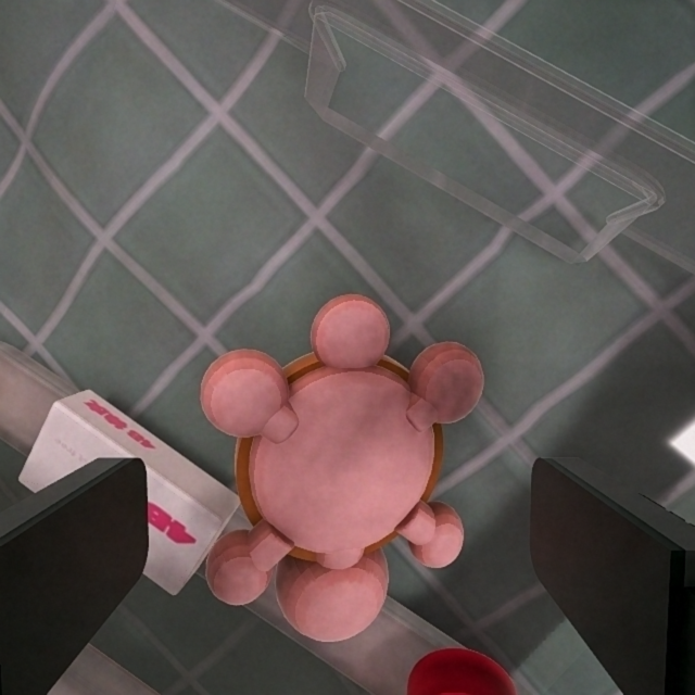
Can you tell how far the turtle toy at pixel (332, 418) is from the camera (meters)? Digits only.
0.093
I'd like the distance from the camera to point (401, 451). [meters] Digits only.
0.099
Is it point (184, 532) or point (331, 516) that's farther from the camera?
point (184, 532)
What is the Euclidean distance between point (401, 451) and the turtle toy at pixel (332, 418) (meters)? Digits only.
0.017
I need to know which is nearer the camera, point (626, 91) or point (552, 508).
point (552, 508)
Distance from point (552, 508) to point (331, 516) (meters)? Digits only.
0.043
What distance is point (366, 576) from the camera at (meters)? Digits only.
0.112
